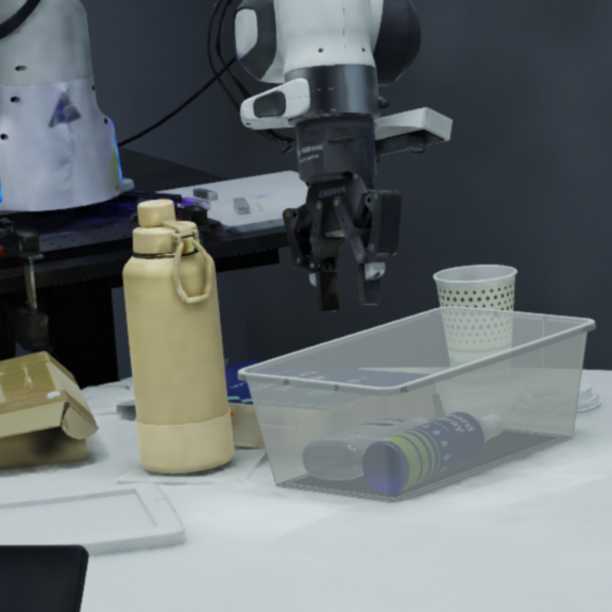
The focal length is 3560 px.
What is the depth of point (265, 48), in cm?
338.6
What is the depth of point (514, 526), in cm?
319.2
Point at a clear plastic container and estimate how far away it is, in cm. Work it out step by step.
Position in the image: (425, 381)
Edges: (266, 451), (584, 353)
Apparent size = sqrt((584 - 266)^2 + (451 - 353)^2) = 333 px
True size: about 33.6 cm
Depth = focal length * true size / apparent size = 3560 * 33.6 / 333 = 359.2 cm
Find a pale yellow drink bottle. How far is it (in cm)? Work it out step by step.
Position in the image: (193, 379)
Edges: (166, 253), (188, 471)
Apparent size = sqrt((188 - 166)^2 + (471 - 253)^2) = 219 px
True size: about 21.4 cm
Depth = focal length * true size / apparent size = 3560 * 21.4 / 219 = 347.9 cm
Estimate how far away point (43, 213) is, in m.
3.984
